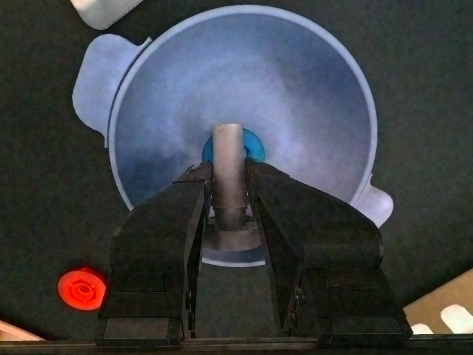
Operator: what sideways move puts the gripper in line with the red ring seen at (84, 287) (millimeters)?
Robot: Left 106 millimeters.
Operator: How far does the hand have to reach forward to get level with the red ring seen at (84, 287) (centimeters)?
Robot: 0.7 centimeters.
